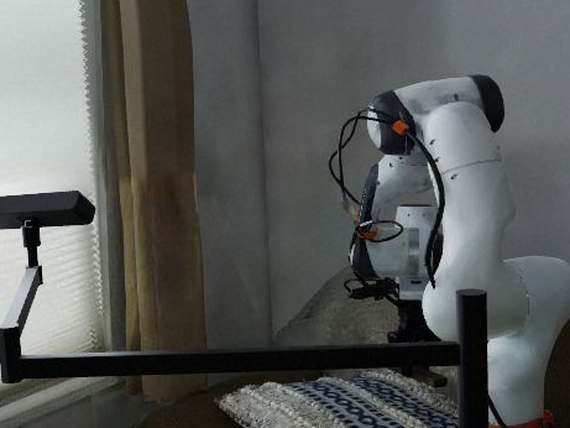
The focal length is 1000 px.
What's the distance from my viewpoint to the beige curtain at (162, 238)? Answer in feet.
=> 7.1 ft.
What's the distance from my viewpoint to pixel (235, 99)? Answer in feet.
=> 9.5 ft.
What's the distance from my viewpoint to pixel (459, 410)? Answer in feet.
=> 3.3 ft.
What's the distance from my viewpoint to pixel (286, 10)? Answer in feet.
=> 9.6 ft.
What's the distance from my viewpoint to pixel (552, 76)? Answer in feet.
=> 8.5 ft.
What's the distance from my viewpoint to pixel (121, 212)? Answer in feet.
=> 7.3 ft.
